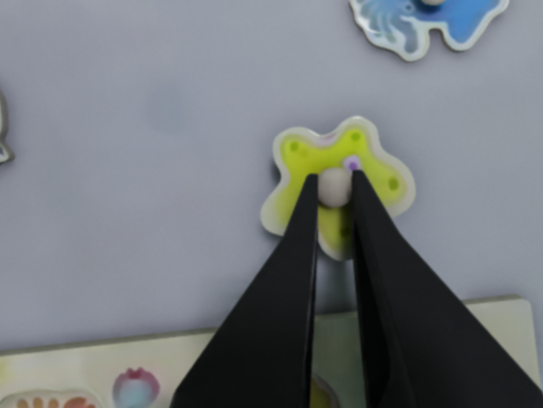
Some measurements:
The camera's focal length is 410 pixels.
Say the depth of the spot at (205, 137). Reply in plain English.
Answer: I'd say 17.1 centimetres.
How far back from the lens is the spot at (21, 380)? Reply in plain English.
Answer: 18.6 centimetres.
At what distance from the camera does the spot at (495, 156) appear? Reply in plain English.
Answer: Somewhere near 15.9 centimetres.
